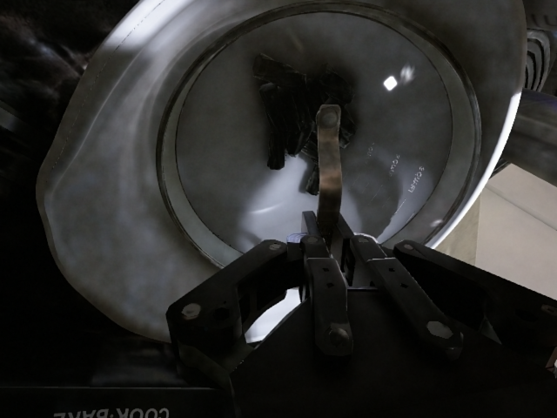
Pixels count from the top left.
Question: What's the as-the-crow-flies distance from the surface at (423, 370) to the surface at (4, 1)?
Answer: 25.6 cm

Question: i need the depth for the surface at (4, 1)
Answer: 14.3 cm

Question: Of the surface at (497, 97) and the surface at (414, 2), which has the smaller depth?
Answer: The surface at (414, 2)

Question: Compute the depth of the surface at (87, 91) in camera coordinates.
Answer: 7.6 cm

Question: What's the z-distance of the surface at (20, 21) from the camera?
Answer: 15.0 cm

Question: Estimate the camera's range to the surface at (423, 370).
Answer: 6.4 cm

